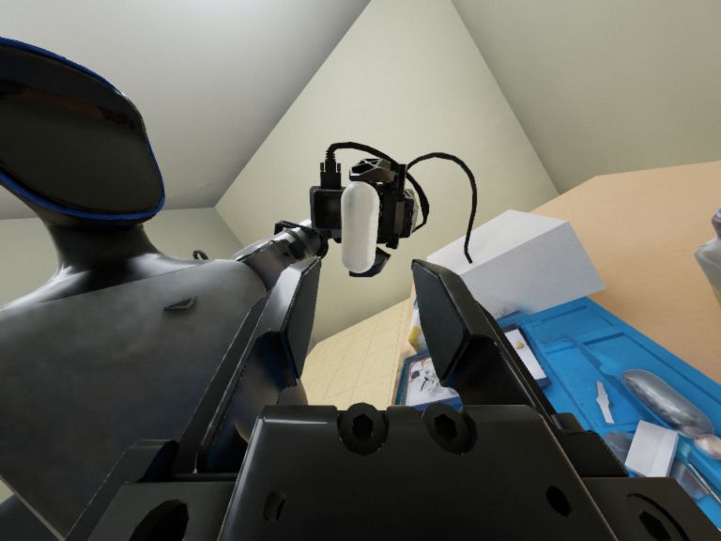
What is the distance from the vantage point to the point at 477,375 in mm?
60

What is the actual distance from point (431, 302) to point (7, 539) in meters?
0.901

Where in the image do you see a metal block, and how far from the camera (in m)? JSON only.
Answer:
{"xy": [660, 453], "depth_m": 0.141}

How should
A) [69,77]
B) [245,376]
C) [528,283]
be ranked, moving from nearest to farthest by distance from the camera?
[245,376]
[69,77]
[528,283]

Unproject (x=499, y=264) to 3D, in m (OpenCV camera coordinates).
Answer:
(0.205, -0.009, 0.309)

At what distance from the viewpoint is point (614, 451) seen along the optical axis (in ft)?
0.511

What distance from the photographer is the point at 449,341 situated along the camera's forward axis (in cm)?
6.4

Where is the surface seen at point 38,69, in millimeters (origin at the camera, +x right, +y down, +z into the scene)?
(-231, -144, 151)

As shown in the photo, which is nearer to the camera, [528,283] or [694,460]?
[694,460]

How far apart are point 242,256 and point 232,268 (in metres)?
0.035

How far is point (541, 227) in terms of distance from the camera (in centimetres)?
29.9

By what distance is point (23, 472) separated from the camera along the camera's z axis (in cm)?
11.5

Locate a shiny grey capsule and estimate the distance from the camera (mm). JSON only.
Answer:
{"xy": [684, 425], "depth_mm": 141}

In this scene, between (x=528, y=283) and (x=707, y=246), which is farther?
(x=528, y=283)

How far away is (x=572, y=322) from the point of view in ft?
0.890

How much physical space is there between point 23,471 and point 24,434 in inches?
0.77

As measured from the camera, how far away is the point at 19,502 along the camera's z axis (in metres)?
0.417

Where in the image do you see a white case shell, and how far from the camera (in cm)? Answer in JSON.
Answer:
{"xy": [357, 212], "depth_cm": 12.4}

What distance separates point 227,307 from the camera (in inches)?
8.43

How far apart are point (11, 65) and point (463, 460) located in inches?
12.48
